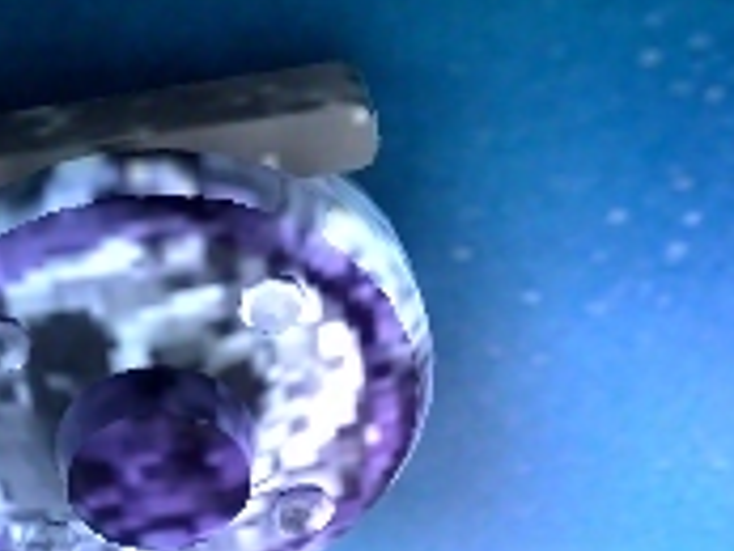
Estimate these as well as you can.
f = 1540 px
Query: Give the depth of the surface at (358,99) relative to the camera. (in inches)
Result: Depth: 5.1 in.
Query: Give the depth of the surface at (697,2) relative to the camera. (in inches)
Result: Depth: 5.5 in.
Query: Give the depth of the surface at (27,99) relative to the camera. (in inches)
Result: Depth: 5.3 in.
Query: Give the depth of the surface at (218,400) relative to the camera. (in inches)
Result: Depth: 5.2 in.
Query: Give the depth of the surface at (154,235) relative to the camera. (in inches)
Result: Depth: 5.0 in.
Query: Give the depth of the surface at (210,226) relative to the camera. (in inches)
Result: Depth: 5.1 in.
